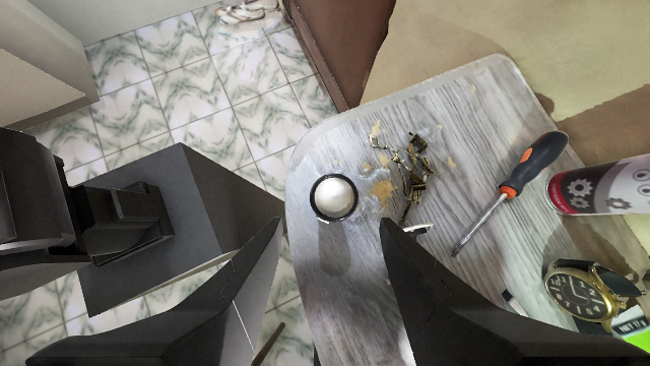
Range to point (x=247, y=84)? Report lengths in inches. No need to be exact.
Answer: 49
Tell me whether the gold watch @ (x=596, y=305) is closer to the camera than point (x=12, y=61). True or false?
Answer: True.
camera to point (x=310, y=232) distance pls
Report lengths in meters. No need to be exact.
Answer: 0.22
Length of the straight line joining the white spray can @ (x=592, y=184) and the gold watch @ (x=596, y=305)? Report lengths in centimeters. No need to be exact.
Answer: 11
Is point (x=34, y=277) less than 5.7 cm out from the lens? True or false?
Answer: False.
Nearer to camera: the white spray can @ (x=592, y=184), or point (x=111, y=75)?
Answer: white spray can @ (x=592, y=184)
